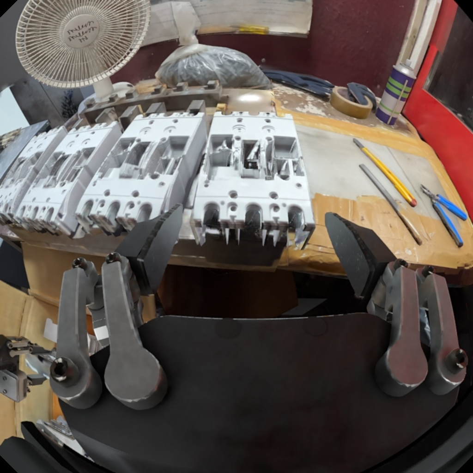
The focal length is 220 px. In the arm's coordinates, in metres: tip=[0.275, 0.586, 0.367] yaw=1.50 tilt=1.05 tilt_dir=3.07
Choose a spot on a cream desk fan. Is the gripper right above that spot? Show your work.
Cream desk fan: pixel (91, 40)
Spot straight below the gripper: (242, 311)
Gap right in the image ≈ -0.269 m
Gap up in the image ≈ 0.304 m
Image right, in the arm's axes = (cos(yaw), sin(yaw)) = (cos(1.50), sin(1.50)) = (0.071, 0.997)
Image up, in the arm's axes = (-sin(yaw), cos(yaw)) = (-0.997, 0.071)
Move = gap right × image right + gap up × image up = -0.269 × (0.071, 0.997) + 0.304 × (-0.997, 0.071) = (-0.322, -0.247) m
New position = tip + move = (0.275, 0.586) + (-0.322, -0.247) = (-0.047, 0.339) m
Length of the move = √((-0.322)² + (-0.247)²) = 0.406 m
Lined up (within 0.02 m)? 0.406 ≥ 0.02, so no
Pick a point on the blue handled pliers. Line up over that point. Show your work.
Blue handled pliers: pixel (457, 213)
Spot straight below the gripper: (242, 311)
Gap right in the image ≈ 0.378 m
Gap up in the image ≈ 0.091 m
Image right, in the arm's axes = (cos(yaw), sin(yaw)) = (cos(1.50), sin(1.50)) = (0.071, 0.997)
Image up, in the arm's axes = (-sin(yaw), cos(yaw)) = (-0.997, 0.071)
Move = gap right × image right + gap up × image up = 0.378 × (0.071, 0.997) + 0.091 × (-0.997, 0.071) = (-0.064, 0.383) m
New position = tip + move = (0.275, 0.586) + (-0.064, 0.383) = (0.211, 0.969) m
Length of the move = √((-0.064)² + 0.383²) = 0.388 m
Lined up before moving (within 0.02 m)? 0.388 ≥ 0.02, so no
